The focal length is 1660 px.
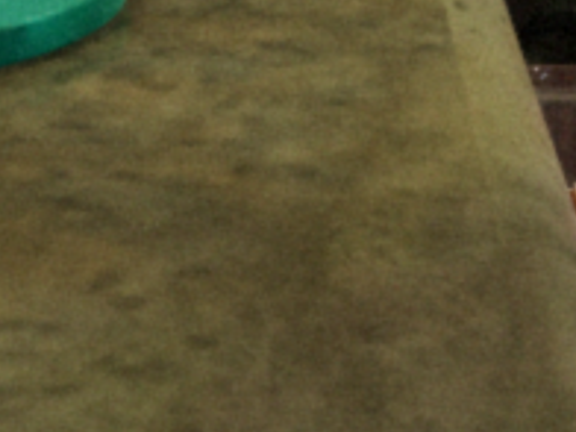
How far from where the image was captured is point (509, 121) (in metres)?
0.246

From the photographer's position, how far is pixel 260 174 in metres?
0.227

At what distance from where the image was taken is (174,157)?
0.762 ft

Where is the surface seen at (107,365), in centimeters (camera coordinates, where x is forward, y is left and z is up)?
(18.1, 1.9, -1.6)

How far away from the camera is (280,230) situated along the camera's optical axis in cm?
21.1

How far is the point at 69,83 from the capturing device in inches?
10.19

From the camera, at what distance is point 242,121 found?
0.800 ft

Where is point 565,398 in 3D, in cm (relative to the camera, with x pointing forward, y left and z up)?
(17.5, -2.9, -1.9)

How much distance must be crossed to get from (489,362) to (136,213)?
57 mm

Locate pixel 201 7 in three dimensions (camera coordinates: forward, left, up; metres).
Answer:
(0.292, 0.015, 0.037)

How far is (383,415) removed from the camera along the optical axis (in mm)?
172

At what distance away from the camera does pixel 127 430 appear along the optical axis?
0.170 metres

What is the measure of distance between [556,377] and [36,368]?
0.056m

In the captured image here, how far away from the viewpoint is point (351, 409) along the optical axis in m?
0.173
